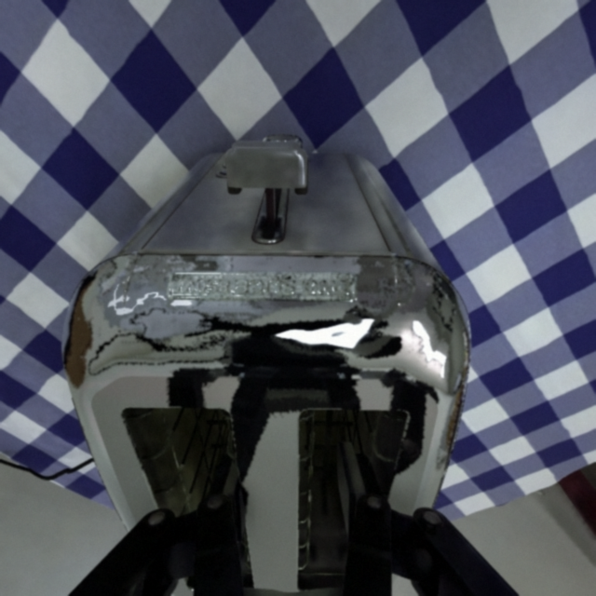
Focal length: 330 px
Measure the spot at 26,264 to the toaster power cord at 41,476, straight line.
About 256 millimeters.
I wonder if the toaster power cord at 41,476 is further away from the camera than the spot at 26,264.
yes
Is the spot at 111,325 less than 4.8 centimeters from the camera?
no
